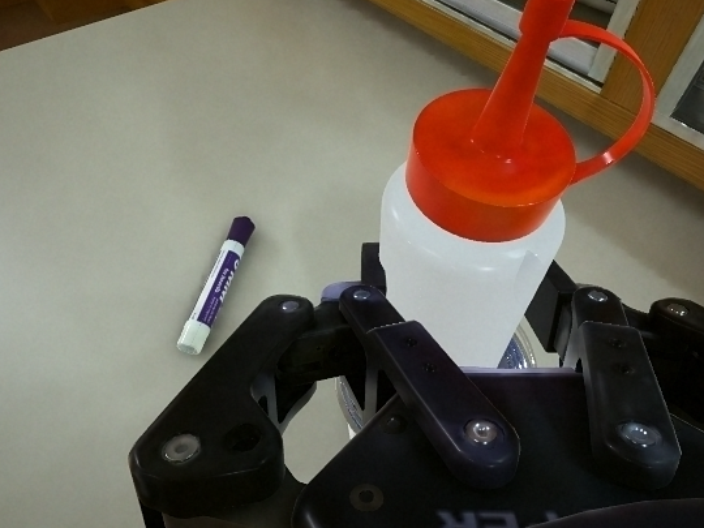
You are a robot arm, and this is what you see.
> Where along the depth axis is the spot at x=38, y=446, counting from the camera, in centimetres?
30.3 centimetres
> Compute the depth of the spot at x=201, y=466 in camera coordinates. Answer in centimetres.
7.4 centimetres
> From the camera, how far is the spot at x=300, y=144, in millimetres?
473 millimetres
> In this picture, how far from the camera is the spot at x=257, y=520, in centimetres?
7.6 centimetres
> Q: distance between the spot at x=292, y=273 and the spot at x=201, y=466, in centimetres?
30.6 centimetres
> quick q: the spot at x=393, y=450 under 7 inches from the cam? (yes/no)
yes
